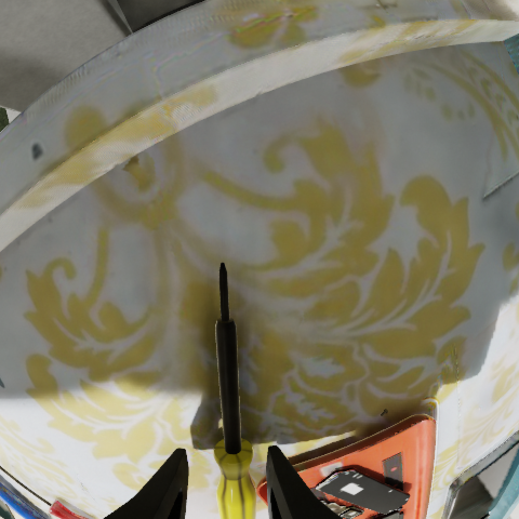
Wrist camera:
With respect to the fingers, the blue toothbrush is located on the left.
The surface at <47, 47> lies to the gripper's left.
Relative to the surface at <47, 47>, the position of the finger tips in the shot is lower.
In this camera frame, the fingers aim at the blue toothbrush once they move down.
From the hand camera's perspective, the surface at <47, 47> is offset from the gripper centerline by 247 millimeters up.
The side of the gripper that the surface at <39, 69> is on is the left.
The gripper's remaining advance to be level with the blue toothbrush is 8 millimeters.
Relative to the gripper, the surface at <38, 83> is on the left.
